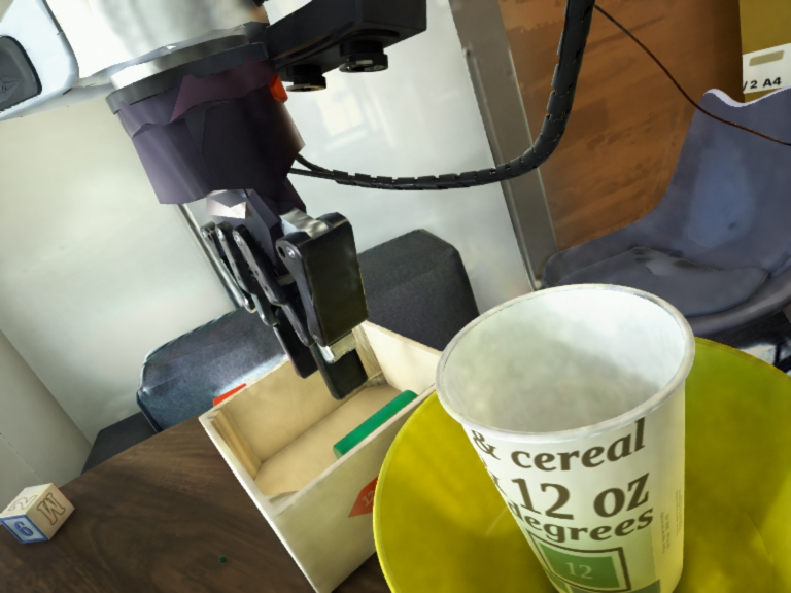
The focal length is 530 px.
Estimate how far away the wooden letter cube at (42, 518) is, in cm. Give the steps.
Actual span ~ 4.3 cm
Endpoints: (18, 494), (56, 532)
Span in the image = sqrt((56 - 18)**2 + (532 - 494)**2) = 54 px
Distance from the camera = focal length * actual span / span in the image = 530 * 4.3 / 54 = 42.2 cm
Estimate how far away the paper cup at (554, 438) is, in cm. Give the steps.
Actual span ~ 7.0 cm
Endpoints: (469, 438), (684, 438)
Span in the image = 684 - 469 = 215 px
Distance from the camera = focal length * actual span / span in the image = 530 * 7.0 / 215 = 17.3 cm
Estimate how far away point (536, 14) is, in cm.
164.7
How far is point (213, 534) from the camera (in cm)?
34.0
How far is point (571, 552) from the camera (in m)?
0.19
